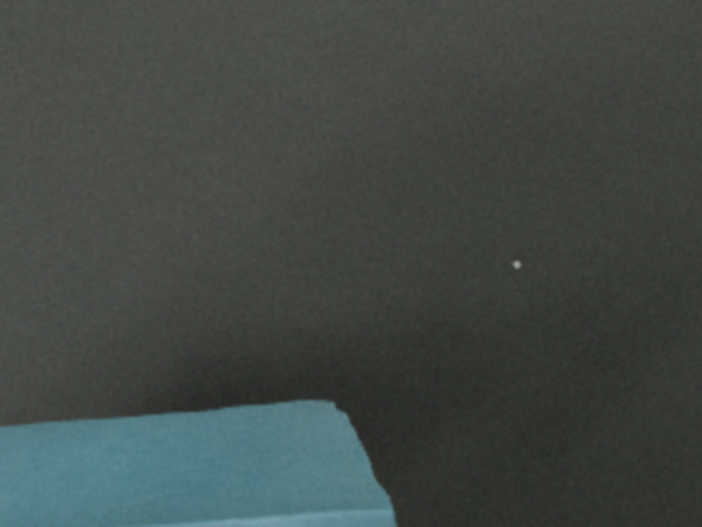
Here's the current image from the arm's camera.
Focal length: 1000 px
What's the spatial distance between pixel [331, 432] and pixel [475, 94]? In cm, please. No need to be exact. Roughly 14 centimetres.
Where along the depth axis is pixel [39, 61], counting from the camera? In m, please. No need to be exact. Roughly 0.24 metres.
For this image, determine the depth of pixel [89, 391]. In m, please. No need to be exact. Roughly 0.24 metres.
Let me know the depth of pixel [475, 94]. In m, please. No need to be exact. Roughly 0.27 metres.
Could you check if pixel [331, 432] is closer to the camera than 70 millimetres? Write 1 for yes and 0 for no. 0
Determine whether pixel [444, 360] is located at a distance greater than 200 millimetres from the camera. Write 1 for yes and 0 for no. 1
